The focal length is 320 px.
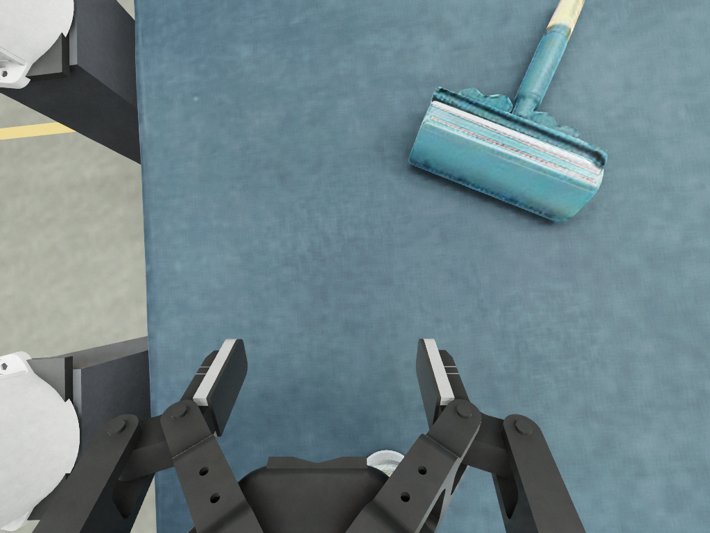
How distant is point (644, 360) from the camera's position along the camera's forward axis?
31.6 cm

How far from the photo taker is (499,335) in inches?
12.86

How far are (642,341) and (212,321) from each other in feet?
1.461

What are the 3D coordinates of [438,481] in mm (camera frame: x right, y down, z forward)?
(23, 59, 87)

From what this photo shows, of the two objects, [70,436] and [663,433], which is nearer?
[663,433]

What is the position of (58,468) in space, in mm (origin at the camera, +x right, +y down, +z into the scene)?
(-311, 212, 333)

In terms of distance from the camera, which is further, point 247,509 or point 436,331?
point 436,331

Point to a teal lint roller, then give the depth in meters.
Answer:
[507, 172], 0.293 meters

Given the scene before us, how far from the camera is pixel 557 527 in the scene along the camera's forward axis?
0.267 feet

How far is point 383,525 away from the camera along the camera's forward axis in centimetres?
7.6

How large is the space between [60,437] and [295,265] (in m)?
0.304

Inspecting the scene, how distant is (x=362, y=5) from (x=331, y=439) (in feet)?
1.567

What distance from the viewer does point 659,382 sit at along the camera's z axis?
0.313 m

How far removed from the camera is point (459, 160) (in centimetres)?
30.1

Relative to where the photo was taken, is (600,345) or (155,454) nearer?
(155,454)

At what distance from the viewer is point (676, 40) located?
0.332 m

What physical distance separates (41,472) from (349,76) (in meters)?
0.521

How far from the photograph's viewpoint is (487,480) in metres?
0.319
